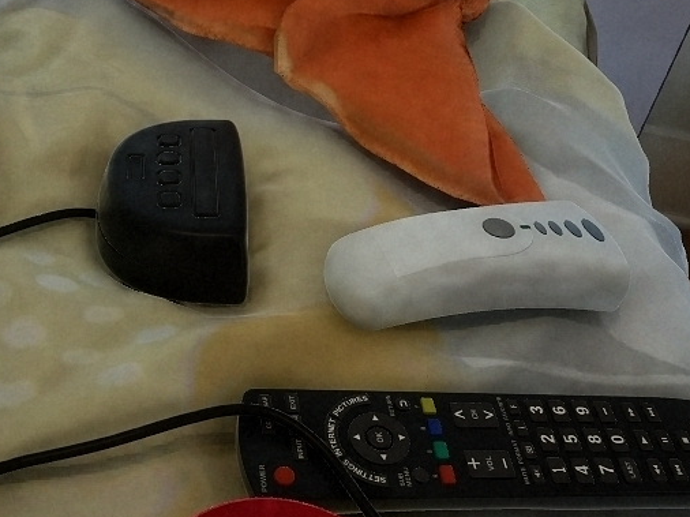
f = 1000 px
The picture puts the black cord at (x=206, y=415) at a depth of 36 cm.
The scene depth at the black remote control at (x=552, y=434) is 40 cm.
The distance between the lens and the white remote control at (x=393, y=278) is 42 cm.
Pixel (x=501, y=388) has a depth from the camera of 43 cm.
